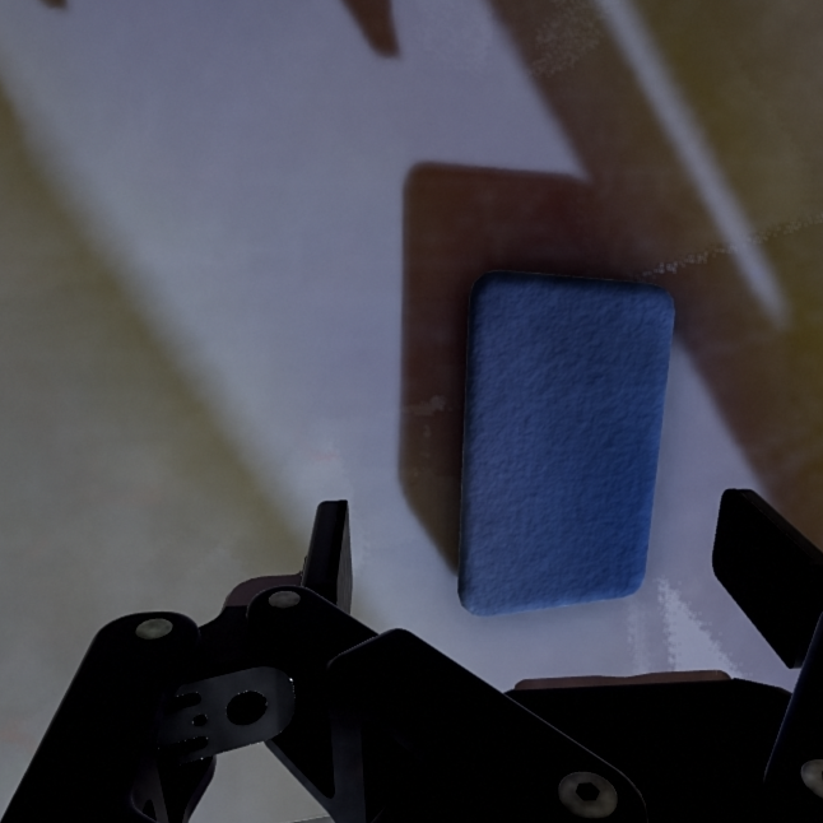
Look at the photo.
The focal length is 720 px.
How wide must the gripper open to fit around the blue sponge?
5.8cm

Depth reading at the blue sponge?
21.0cm

Check the length of the blue sponge.
10.0cm

